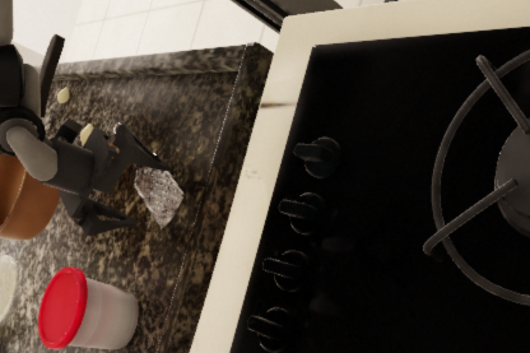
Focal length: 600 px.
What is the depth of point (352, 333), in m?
0.502
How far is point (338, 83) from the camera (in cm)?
57.2
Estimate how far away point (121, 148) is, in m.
0.721
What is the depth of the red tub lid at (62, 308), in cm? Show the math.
Actual size ≈ 10.8 cm
Opposite edges: (51, 349), (74, 267)
Size in the image = √((74 − 51)² + (349 − 267)²) = 85 px
Distance from the camera = focal length × actual size ÷ size in the image = 600 × 10.8 ÷ 85 = 76.2 cm
